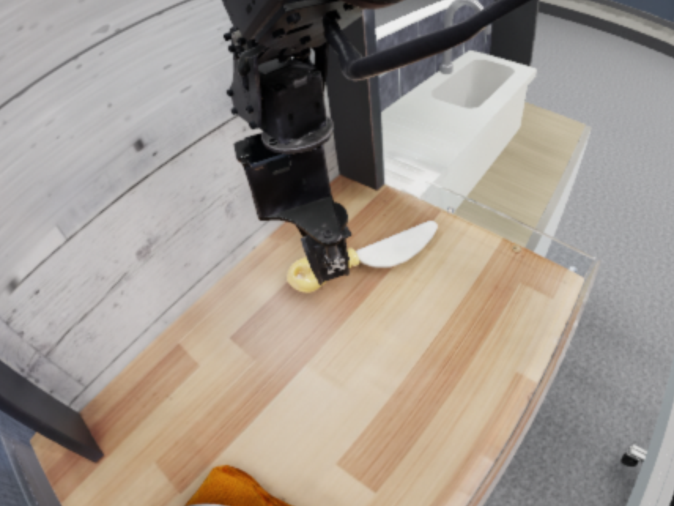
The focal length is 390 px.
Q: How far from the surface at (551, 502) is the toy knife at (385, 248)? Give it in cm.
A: Approximately 71.8 centimeters.
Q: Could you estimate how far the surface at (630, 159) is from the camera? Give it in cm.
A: Around 122.7 centimeters.
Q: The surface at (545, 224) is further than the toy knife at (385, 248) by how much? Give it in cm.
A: 15.2 centimeters, approximately.
